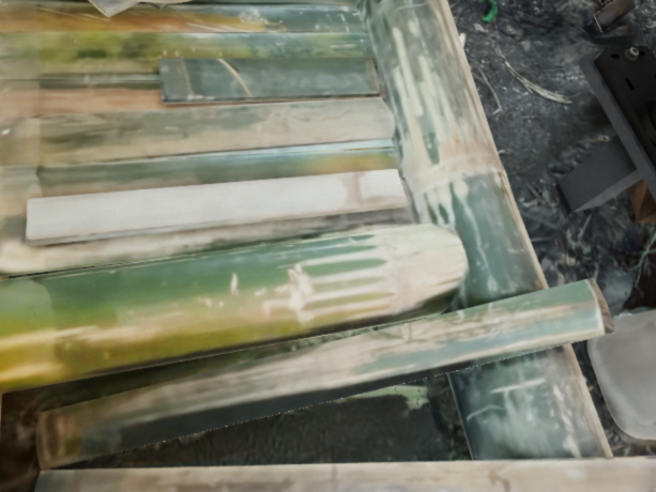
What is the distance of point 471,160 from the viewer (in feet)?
1.465

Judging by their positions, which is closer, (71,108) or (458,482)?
(458,482)

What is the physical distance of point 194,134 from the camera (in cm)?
44.5

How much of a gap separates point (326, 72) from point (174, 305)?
281 mm

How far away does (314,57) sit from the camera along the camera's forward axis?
506 millimetres

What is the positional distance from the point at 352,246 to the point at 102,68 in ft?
0.951

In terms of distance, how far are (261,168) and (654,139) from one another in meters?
0.371

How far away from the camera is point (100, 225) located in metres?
0.385

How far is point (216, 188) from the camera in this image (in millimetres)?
418

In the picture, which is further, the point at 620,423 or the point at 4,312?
the point at 620,423

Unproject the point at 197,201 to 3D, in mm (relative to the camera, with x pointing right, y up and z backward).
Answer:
(-112, 38, -410)

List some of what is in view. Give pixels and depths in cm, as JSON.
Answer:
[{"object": "bamboo scrap", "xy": [208, 85], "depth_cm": 45.7}, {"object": "off-white container", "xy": [642, 384], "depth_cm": 43.7}, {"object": "long pale strip", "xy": [213, 198], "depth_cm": 41.4}]

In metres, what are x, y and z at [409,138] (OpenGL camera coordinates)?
(0.081, 0.107, -0.474)

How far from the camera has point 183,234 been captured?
1.323 feet

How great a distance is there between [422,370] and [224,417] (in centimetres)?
16.7

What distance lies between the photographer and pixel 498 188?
1.458ft

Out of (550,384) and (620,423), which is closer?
(550,384)

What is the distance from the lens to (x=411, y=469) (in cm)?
36.4
